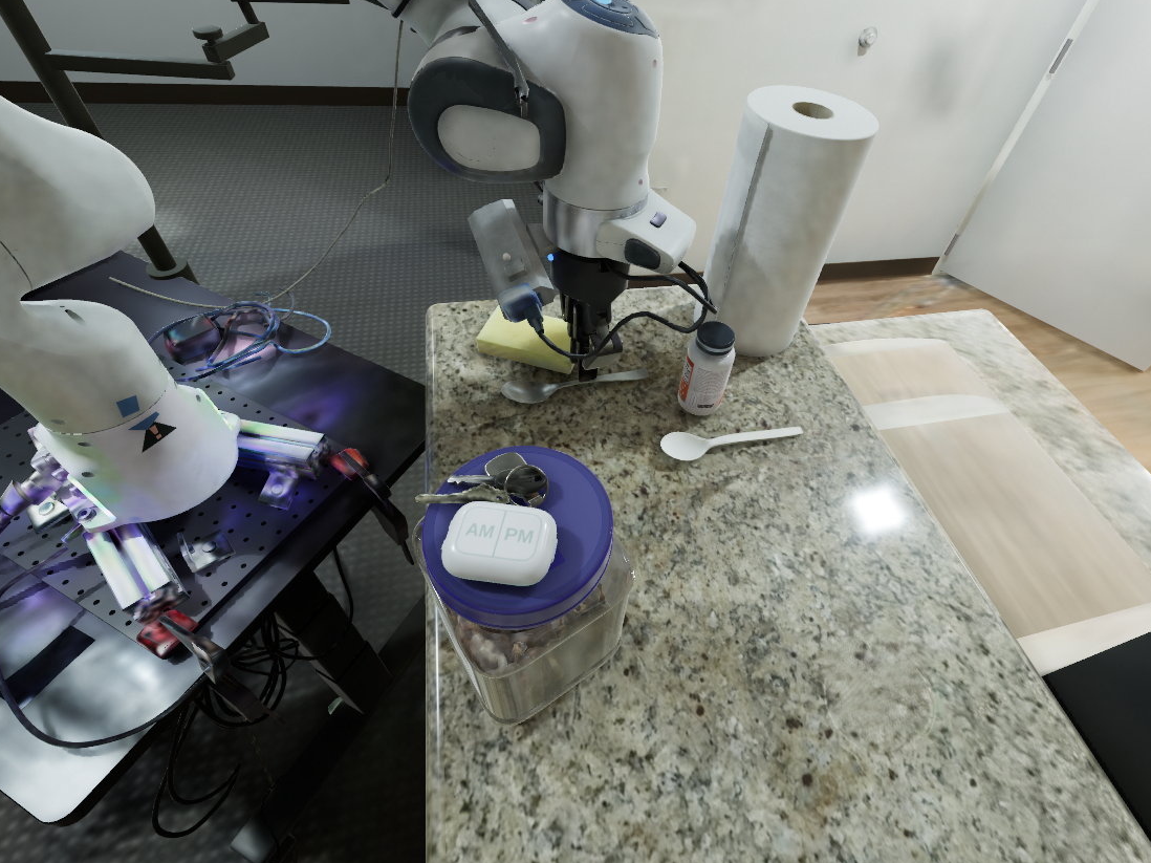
For a two-finger grasp, how wide is the white case in millimetres? Don't use digits. sixty millimetres
For the log: distance between the white case at [495, 526] and the white paper towel roll at [778, 152] in millimetres? Don't use digits. four hundred thirty-two millimetres
Which is at a greater distance from the camera, the white case or the spoon at [679, 447]? the spoon
checking depth order, the keys or the white paper towel roll nearer the camera? the keys
Please report the distance between the lens and the metal spoon at [541, 391]. [millimetres] Don't use digits. six hundred forty-five millimetres
